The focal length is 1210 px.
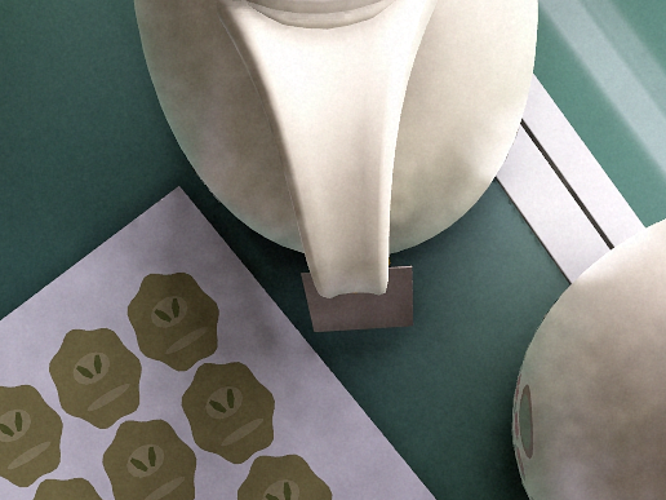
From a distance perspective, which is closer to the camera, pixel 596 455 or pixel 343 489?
pixel 596 455

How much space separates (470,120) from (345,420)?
0.160m

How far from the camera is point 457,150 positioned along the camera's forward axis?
0.391 meters

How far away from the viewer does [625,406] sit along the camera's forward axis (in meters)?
0.321

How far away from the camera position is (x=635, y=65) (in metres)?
0.519

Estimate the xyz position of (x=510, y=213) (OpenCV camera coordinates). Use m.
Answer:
(0.074, -0.015, 0.507)

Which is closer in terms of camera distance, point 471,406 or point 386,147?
point 386,147

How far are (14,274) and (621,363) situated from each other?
11.03 inches

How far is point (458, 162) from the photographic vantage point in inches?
15.83

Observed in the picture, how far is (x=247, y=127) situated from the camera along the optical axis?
0.360 meters

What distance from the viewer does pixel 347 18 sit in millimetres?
306

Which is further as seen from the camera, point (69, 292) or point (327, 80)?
point (69, 292)

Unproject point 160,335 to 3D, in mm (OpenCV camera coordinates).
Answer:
(-70, 35, 499)

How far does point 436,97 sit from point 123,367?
20.8 cm

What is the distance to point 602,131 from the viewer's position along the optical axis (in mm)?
513

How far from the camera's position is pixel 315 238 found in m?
0.331

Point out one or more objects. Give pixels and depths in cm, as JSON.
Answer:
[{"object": "white pitcher", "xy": [314, 167], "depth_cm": 31.6}]

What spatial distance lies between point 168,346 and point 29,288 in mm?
64
